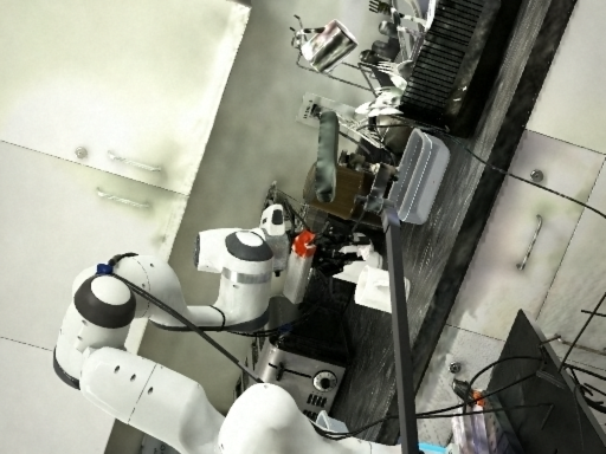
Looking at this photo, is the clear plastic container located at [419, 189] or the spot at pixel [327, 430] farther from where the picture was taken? The clear plastic container located at [419, 189].
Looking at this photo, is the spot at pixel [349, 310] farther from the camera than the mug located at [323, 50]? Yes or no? Yes.
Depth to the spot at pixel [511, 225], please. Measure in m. 2.64 m.
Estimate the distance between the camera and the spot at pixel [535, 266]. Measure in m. 2.67 m.
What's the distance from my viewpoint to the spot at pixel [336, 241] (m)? 2.86 m.
